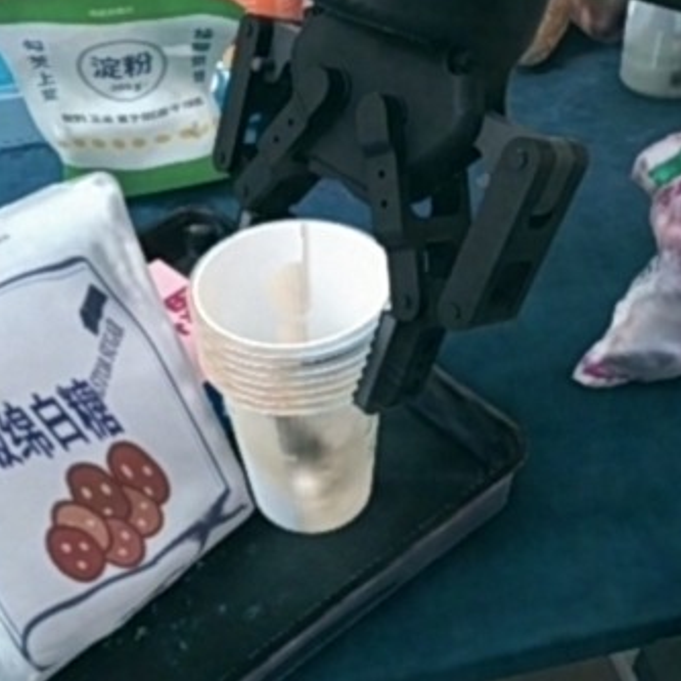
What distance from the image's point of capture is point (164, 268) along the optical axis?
0.48 meters

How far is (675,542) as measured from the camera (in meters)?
0.41

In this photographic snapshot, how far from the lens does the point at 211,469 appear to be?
37.4 centimetres

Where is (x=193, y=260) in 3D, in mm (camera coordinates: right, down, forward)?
(-98, -53, 556)

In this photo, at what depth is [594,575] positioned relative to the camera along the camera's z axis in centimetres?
39.6

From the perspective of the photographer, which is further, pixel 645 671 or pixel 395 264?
pixel 645 671

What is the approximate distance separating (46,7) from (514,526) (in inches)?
14.74

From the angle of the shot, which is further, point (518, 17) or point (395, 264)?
point (395, 264)

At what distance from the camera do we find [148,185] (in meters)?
0.61

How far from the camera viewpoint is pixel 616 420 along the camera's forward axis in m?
0.46

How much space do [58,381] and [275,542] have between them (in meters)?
0.13

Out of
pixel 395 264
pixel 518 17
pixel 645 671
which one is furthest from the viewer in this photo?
pixel 645 671

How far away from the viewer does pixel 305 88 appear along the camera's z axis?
276mm

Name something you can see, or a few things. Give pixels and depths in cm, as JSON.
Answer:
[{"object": "white seasoning bag", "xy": [78, 465], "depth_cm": 33.5}, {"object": "cup", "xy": [663, 39], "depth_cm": 66.9}]

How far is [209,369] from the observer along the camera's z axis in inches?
11.59

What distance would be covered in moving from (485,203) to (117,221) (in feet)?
0.55

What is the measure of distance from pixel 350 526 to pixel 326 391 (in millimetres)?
144

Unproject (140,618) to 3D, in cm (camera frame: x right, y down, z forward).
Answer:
(-8.9, 12.2, 37.3)
